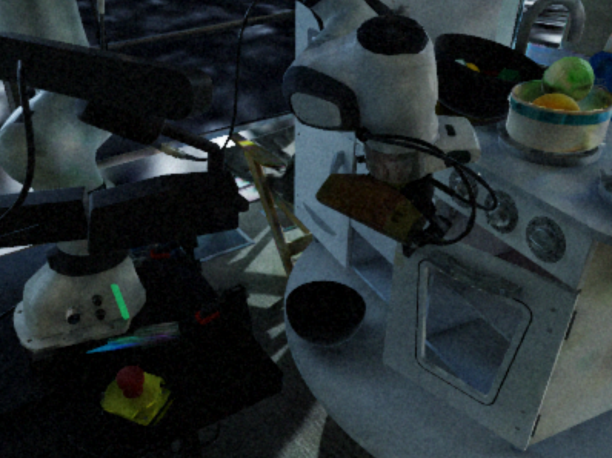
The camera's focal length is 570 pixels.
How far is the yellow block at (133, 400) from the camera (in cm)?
83.4
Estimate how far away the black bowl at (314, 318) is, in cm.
114.7
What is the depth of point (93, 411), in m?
0.855
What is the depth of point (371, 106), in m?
0.607
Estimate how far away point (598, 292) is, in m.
0.694
